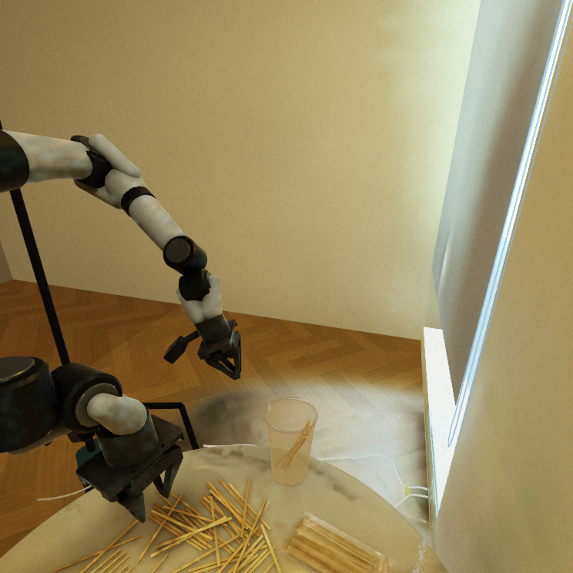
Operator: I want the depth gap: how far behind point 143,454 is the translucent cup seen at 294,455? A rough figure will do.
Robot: ~11 in
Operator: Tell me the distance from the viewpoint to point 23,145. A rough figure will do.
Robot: ~22 in
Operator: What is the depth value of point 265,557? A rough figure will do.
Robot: ~23 in
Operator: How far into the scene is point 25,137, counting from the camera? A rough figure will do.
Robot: ~23 in
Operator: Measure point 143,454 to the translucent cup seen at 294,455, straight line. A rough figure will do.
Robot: ~14 in
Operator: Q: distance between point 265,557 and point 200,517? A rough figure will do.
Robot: ~6 in
